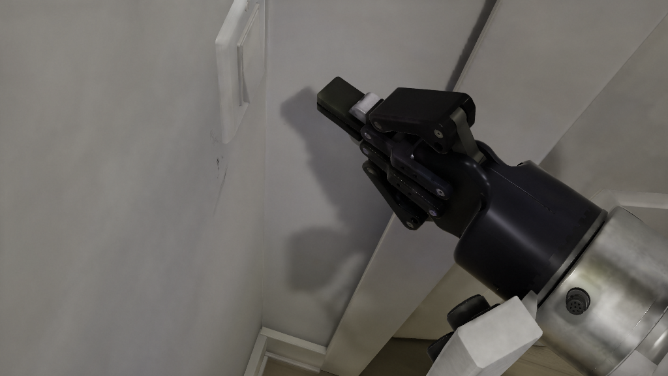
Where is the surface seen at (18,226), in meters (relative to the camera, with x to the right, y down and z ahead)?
(-0.097, 0.012, 0.213)

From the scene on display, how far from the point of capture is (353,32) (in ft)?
1.550

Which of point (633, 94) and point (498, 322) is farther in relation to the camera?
point (633, 94)

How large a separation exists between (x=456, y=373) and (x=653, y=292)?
10.5 centimetres

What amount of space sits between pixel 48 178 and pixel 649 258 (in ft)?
0.933

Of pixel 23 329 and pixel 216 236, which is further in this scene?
pixel 216 236

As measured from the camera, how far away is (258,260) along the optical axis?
0.929m

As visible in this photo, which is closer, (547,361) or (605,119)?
(605,119)

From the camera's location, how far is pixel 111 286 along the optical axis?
1.072ft

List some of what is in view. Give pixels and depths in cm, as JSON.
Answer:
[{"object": "light switch rocker", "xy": [255, 74], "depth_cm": 44.7}]

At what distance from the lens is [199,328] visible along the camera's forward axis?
24.93 inches

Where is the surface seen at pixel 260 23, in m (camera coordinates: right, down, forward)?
(-0.046, -0.104, 0.434)

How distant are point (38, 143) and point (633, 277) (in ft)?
0.920

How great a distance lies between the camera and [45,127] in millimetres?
209

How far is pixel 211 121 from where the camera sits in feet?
1.360

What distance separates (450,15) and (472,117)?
8.9cm

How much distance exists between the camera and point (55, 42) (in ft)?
0.649

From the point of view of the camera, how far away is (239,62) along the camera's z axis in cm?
41.0
